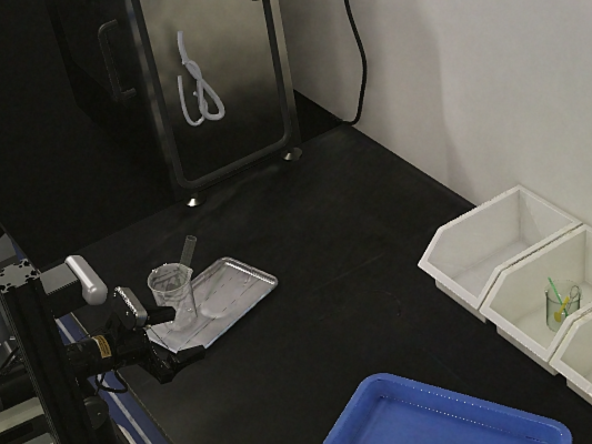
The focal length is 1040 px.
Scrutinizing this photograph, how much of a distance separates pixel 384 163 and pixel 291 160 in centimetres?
20.6

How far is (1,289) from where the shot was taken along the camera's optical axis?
41.12 inches

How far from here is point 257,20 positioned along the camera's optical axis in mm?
2044

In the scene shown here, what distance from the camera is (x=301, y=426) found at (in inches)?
65.15

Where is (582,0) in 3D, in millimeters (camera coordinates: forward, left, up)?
(1546, -426, 330)

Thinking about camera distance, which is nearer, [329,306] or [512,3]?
[512,3]

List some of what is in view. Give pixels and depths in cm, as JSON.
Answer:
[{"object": "clear test tube", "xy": [186, 262], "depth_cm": 182.7}, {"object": "empty white bin", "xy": [512, 225], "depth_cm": 191.3}]

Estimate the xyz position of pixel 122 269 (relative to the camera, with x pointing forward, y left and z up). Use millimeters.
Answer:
(2047, 342, -93)

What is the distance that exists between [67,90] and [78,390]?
1.665 m

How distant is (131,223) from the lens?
2.166 m

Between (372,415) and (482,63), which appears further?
(482,63)

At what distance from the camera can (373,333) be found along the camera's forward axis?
5.911 feet

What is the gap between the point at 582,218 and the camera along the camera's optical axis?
1.776 meters

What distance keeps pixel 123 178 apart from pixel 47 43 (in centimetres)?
79.8

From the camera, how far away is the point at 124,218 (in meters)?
2.185

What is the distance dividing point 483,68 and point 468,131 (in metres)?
0.163

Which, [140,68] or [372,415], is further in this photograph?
[140,68]

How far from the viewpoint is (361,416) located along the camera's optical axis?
1.636 metres
